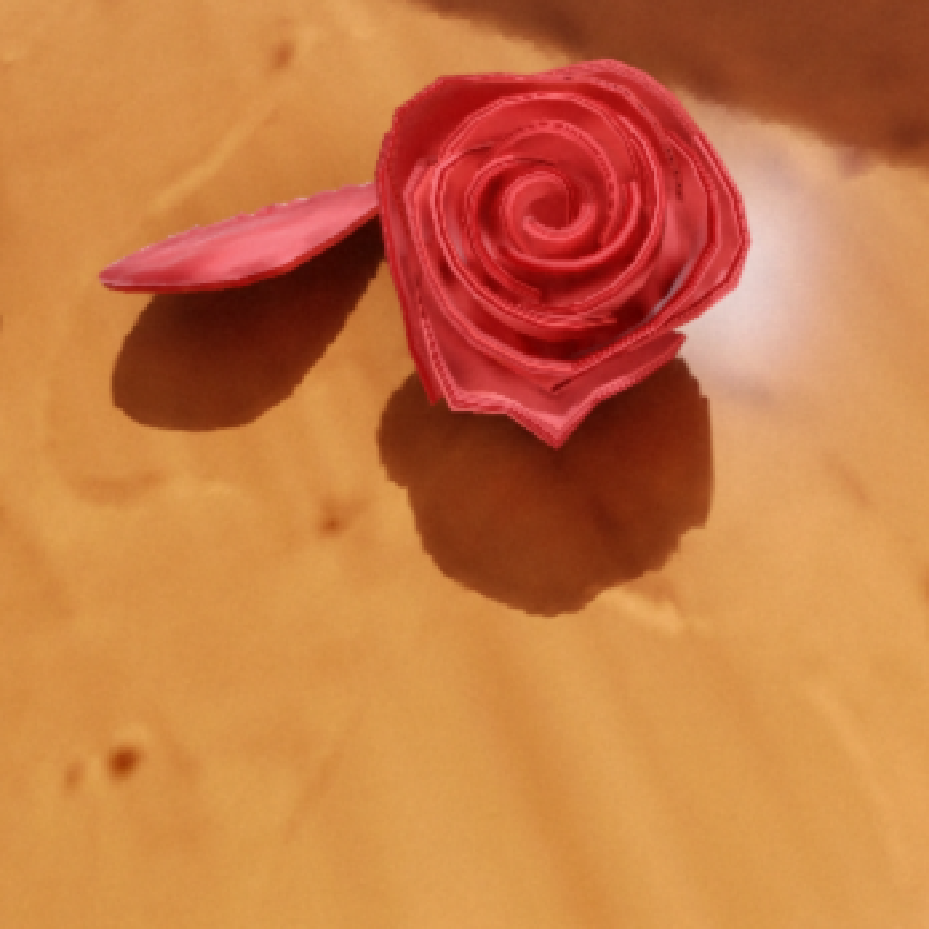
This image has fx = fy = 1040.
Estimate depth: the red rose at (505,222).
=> Roughly 87 millimetres from the viewpoint.
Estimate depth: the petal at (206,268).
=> Roughly 101 millimetres from the viewpoint.
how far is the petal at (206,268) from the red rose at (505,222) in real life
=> Around 33 millimetres, point to point.
